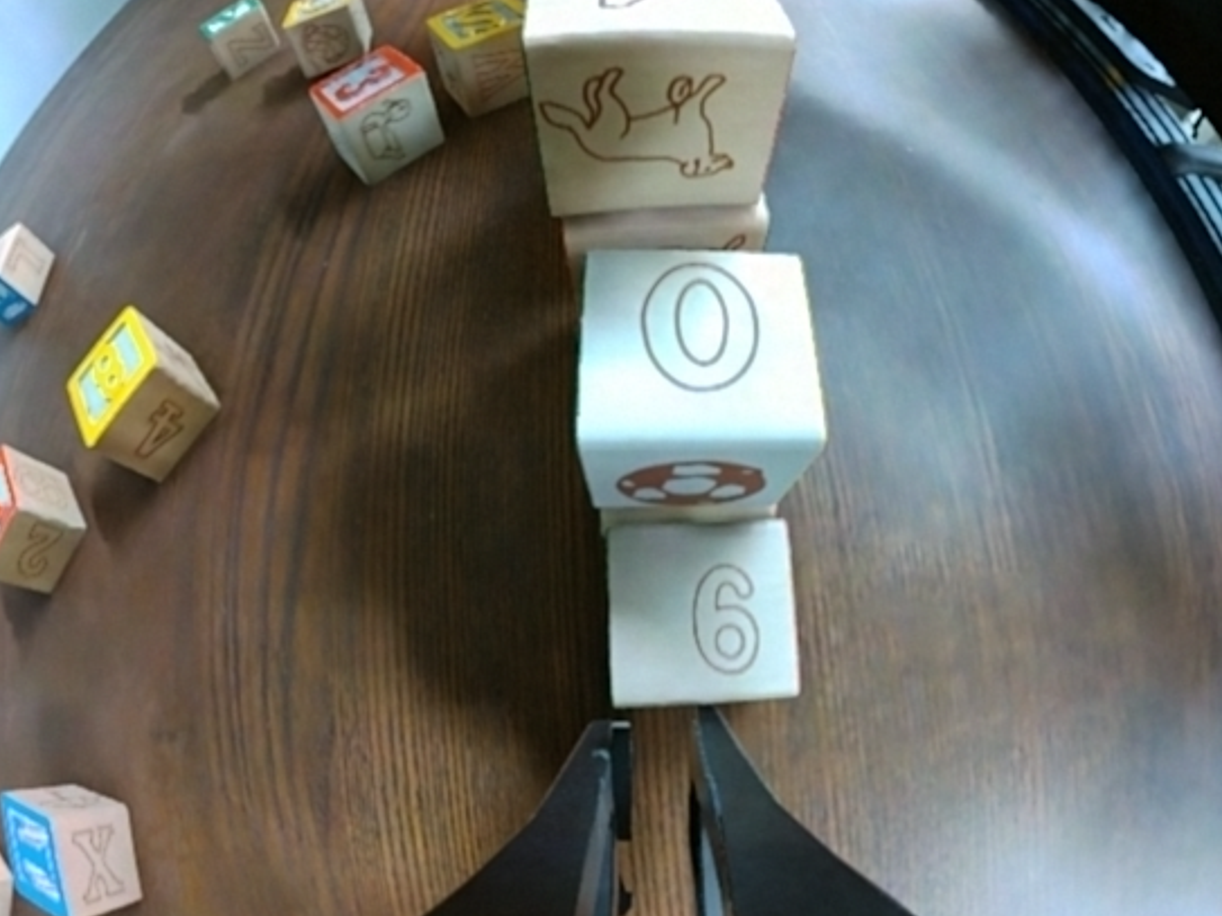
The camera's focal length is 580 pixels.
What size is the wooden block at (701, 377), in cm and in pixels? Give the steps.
Physical size ≈ 3.8 cm
Endpoints: (701, 252), (701, 505)
Apparent size = 505 − 252 = 253 px
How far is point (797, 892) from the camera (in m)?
0.04
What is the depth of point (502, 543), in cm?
12.3
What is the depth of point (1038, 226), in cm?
15.9
